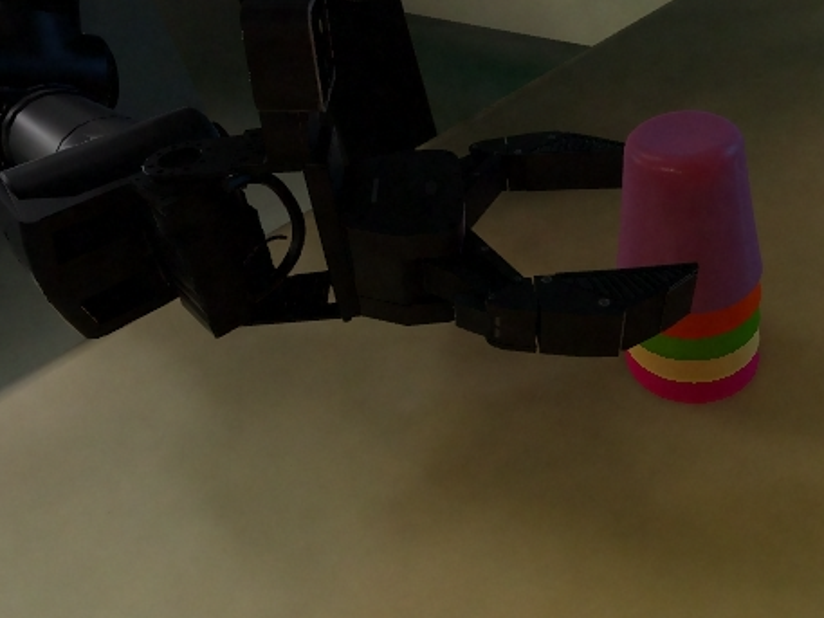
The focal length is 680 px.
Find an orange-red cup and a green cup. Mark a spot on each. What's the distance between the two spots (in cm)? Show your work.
Orange-red cup: at (732, 321), depth ≈ 35.4 cm
Green cup: at (718, 350), depth ≈ 36.2 cm
Gap across the image ≈ 1.7 cm
Depth gap = 36.2 - 35.4 = 0.8 cm
Distance = √(gap across the image² + depth gap²) = √(1.7² + 0.8²) = 1.9 cm
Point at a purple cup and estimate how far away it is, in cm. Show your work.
Position in the image: (673, 215)
Edge pixels: (620, 211), (753, 211)
Apparent span = 753 - 620 = 133 px
True span ≈ 6.5 cm
Depth = focal length × true span / apparent span = 680 × 6.5 / 133 = 33.2 cm
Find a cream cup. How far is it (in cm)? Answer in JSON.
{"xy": [669, 372], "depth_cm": 37.8}
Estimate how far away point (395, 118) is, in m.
0.947
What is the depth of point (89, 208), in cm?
33.1
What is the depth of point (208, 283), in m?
0.339
